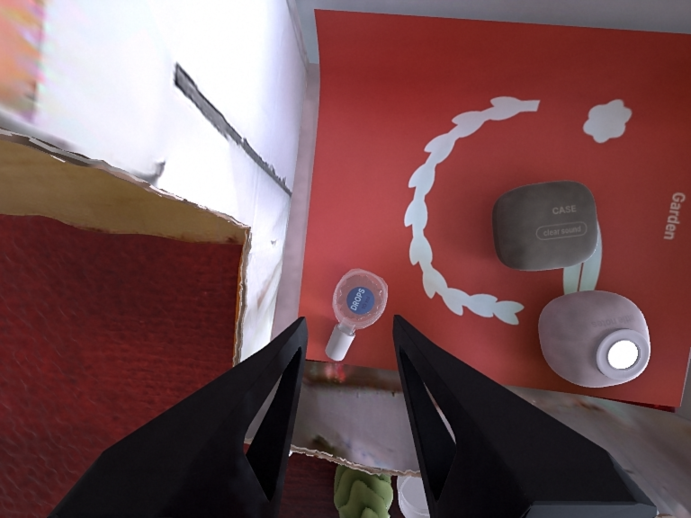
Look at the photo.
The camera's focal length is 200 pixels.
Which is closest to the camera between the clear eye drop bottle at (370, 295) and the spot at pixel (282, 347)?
The spot at pixel (282, 347) is closer.
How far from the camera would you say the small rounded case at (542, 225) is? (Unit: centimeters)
Looks like 10.9cm.
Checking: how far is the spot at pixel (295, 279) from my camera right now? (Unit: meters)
Estimated at 0.141m.
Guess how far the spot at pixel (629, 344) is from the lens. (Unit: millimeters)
Somewhere near 106mm.
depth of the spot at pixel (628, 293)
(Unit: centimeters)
Depth: 13.4cm.
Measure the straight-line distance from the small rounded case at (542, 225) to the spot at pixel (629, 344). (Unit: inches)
Straight line: 3.0in.
